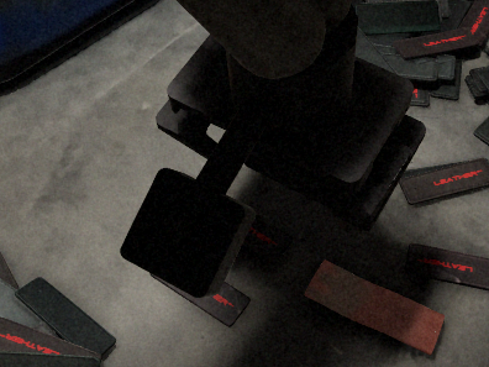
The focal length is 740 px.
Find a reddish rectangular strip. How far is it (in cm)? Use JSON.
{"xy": [395, 318], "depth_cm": 45.7}
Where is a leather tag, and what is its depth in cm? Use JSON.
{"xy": [485, 279], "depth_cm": 47.6}
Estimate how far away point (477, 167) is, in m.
0.52
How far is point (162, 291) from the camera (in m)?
0.47
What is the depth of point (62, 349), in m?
0.42
